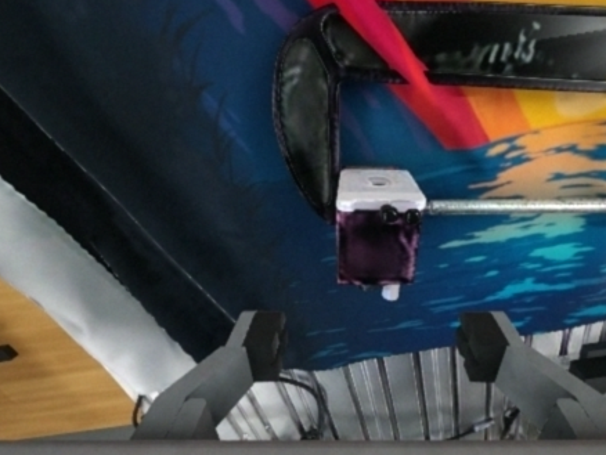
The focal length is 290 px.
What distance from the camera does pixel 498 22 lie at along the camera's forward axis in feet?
0.48

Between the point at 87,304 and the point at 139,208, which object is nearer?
the point at 139,208

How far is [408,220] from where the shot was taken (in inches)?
5.15

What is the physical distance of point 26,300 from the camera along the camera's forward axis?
1.47 meters

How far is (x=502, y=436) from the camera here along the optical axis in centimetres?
34.0

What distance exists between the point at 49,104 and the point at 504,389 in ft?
0.95

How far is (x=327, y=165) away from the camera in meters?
0.20

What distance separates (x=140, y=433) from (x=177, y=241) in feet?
0.62

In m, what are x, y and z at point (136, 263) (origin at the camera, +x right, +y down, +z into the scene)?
(-0.134, 0.030, 0.280)

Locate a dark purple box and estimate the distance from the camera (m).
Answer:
(392, 203), 0.132 m

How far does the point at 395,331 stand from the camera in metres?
0.29

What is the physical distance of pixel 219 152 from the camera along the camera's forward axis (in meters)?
0.23

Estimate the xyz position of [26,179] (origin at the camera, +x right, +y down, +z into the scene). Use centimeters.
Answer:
(-20.1, -3.8, 26.4)

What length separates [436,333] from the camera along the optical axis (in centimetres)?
28.2

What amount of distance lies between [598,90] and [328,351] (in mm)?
314

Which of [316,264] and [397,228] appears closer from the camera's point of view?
[397,228]

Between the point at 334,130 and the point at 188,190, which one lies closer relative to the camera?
the point at 334,130

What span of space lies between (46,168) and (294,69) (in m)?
0.21
